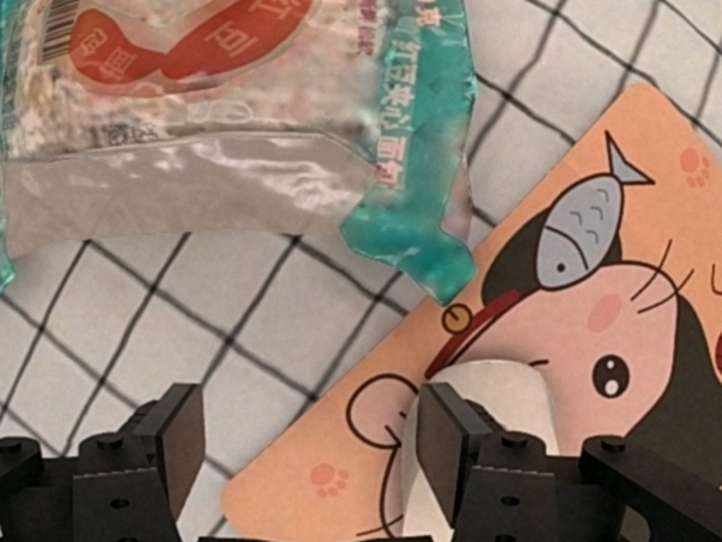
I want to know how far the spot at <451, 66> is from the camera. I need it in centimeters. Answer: I'd estimate 17.0 cm.
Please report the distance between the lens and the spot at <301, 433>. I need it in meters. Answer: That's 0.188 m.
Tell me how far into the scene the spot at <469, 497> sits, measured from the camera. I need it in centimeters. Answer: Estimated at 5.9 cm.
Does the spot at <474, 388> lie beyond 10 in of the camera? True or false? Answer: false
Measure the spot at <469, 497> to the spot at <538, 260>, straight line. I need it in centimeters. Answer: Straight line: 14.3 cm.
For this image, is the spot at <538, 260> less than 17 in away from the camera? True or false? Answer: true
